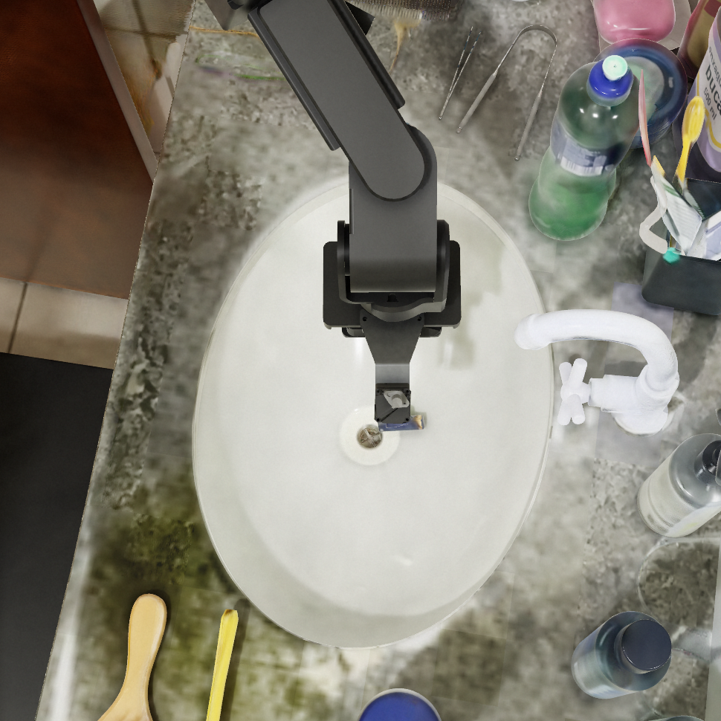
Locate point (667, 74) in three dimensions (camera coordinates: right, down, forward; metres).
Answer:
(0.242, -0.225, 0.983)

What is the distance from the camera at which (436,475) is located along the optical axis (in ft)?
3.50

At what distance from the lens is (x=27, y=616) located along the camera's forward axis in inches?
59.70

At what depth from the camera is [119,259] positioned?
173.9cm

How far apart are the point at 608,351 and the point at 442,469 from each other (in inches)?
7.58

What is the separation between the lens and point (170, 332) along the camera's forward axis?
97.0 centimetres

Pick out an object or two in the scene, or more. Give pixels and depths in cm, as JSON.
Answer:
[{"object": "green bottle", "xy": [580, 200], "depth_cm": 91.4}, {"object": "white faucet handle", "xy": [570, 392], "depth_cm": 89.7}]

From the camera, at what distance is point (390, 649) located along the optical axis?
0.89 m

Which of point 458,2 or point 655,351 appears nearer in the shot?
point 655,351

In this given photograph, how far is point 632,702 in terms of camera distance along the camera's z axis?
2.869 ft

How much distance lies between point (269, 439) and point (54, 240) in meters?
0.79

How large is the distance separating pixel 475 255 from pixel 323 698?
15.39 inches

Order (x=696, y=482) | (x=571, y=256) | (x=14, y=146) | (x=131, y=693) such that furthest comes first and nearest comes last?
(x=14, y=146)
(x=571, y=256)
(x=131, y=693)
(x=696, y=482)

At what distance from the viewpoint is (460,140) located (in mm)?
1016

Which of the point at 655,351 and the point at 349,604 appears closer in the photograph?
the point at 655,351

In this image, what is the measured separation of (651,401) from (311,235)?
0.33 m

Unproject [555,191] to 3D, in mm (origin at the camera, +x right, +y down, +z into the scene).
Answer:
(144, -125, 918)

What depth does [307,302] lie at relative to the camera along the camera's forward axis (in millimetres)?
1074
